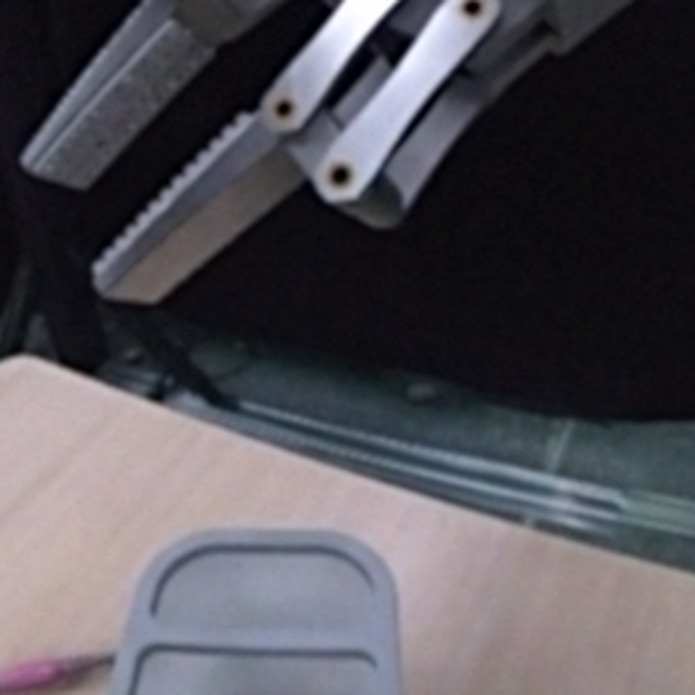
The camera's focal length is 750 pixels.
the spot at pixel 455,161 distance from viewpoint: 1.330 m
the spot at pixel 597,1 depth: 0.145 m
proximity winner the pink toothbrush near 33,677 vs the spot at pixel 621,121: the pink toothbrush near 33,677
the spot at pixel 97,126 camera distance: 0.182 m
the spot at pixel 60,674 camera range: 0.320 m
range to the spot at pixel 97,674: 0.331 m
